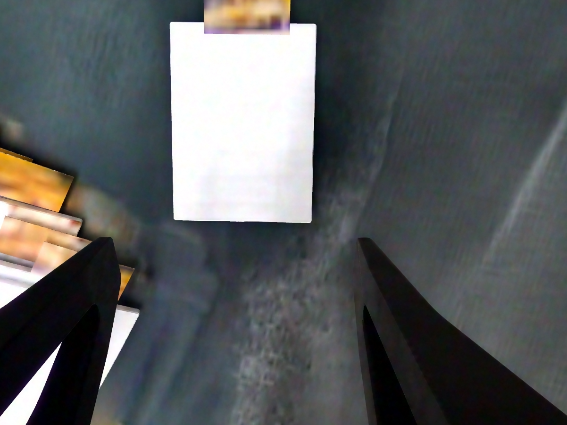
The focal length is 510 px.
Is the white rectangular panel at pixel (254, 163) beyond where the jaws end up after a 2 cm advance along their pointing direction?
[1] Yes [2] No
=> 1
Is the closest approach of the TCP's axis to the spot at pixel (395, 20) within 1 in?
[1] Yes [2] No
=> 2
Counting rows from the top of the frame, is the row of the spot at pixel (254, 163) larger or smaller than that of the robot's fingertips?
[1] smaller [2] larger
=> 1
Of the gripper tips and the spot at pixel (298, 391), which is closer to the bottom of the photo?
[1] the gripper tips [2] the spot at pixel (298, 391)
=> 2
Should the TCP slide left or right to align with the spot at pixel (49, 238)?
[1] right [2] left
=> 2
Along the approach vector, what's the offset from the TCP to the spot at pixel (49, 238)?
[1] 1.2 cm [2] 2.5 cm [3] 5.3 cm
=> 2
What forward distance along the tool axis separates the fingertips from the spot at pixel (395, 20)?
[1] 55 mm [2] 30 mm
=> 1
